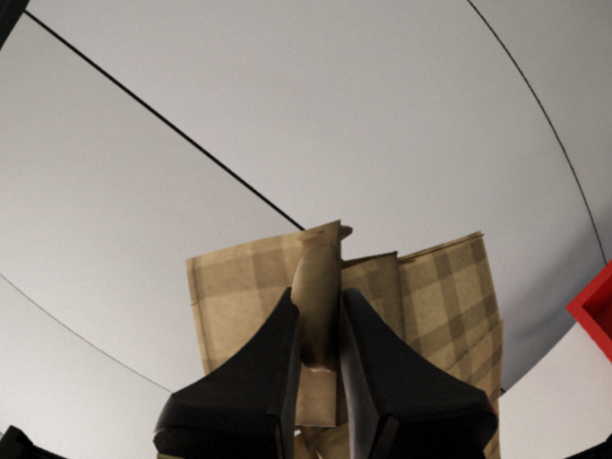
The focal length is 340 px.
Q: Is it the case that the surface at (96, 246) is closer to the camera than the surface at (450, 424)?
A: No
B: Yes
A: A
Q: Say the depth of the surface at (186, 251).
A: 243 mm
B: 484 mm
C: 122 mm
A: B
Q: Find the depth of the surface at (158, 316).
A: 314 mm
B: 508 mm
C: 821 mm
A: B
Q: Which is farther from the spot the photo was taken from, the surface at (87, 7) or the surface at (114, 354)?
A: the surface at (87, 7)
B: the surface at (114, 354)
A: B
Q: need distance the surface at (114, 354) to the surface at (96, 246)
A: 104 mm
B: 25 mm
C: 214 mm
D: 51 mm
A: C
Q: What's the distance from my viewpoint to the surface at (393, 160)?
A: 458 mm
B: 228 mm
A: A
